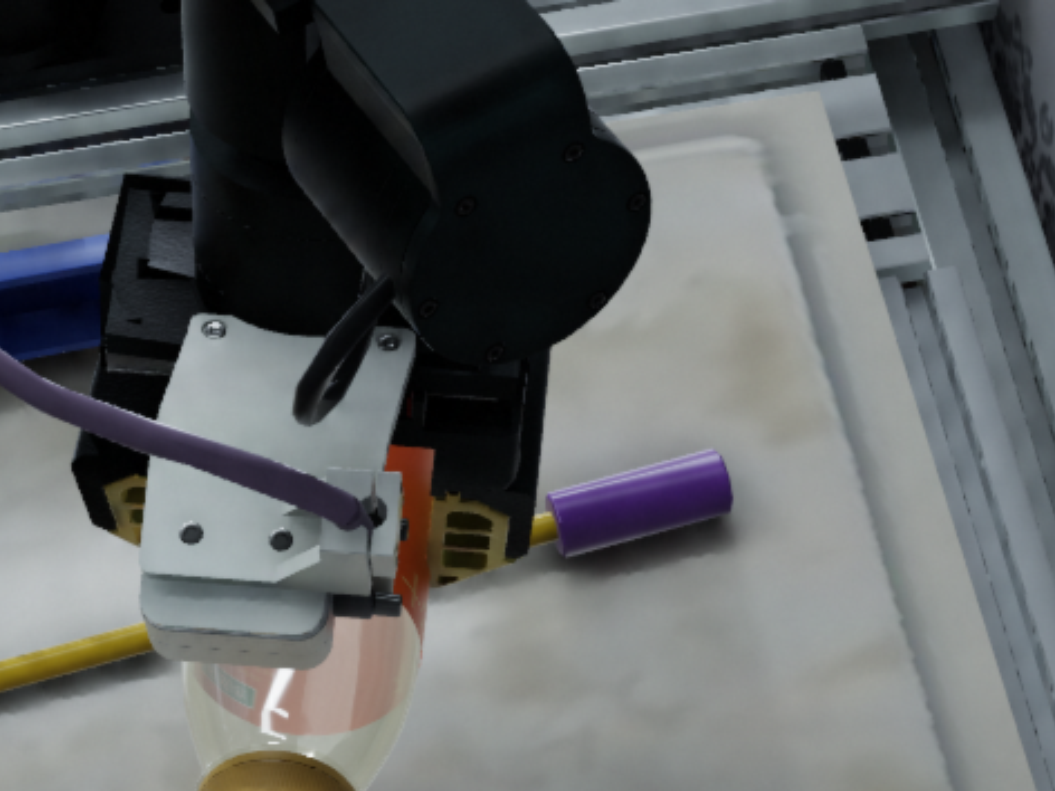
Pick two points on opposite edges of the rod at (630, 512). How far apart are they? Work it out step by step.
Real size ≈ 1.9 cm
Edges: (619, 473), (637, 537)
Apparent size = √((637 - 619)² + (537 - 473)²) = 66 px
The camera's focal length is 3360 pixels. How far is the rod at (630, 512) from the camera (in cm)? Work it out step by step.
Depth = focal length × real size / apparent size = 3360 × 1.9 / 66 = 96.7 cm
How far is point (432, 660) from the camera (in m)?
0.963
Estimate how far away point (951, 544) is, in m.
0.984
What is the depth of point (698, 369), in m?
1.005
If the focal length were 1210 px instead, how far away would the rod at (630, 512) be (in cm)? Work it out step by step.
Depth = focal length × real size / apparent size = 1210 × 1.9 / 66 = 34.8 cm
